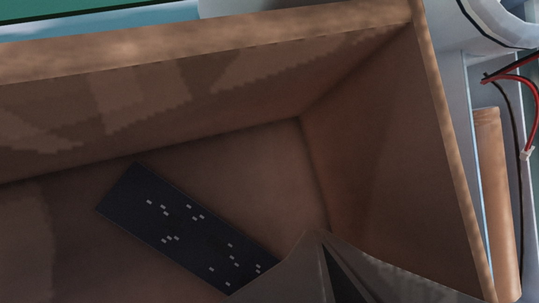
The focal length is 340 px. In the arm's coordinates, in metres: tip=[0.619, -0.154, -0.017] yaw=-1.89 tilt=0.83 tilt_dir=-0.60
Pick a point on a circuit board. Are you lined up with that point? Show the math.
Circuit board: at (158, 225)
Spot straight below the gripper: (284, 231)
Offset right in the image ≈ -0.043 m
Offset up in the image ≈ 0.003 m
Image right, in the arm's axes = (cos(yaw), sin(yaw)) = (cos(-1.89), sin(-1.89)) = (-0.314, -0.949)
Image up, in the arm's axes = (-sin(yaw), cos(yaw)) = (0.949, -0.314)
Move = offset right × image right + offset up × image up = -0.043 × (-0.314, -0.949) + 0.003 × (0.949, -0.314) = (0.016, 0.040) m
New position = tip + move = (0.619, -0.154) + (0.016, 0.040) = (0.635, -0.114) m
Length of the move = √(0.016² + 0.040²) = 0.043 m
Lined up (within 0.02 m)? 0.043 ≥ 0.02, so no
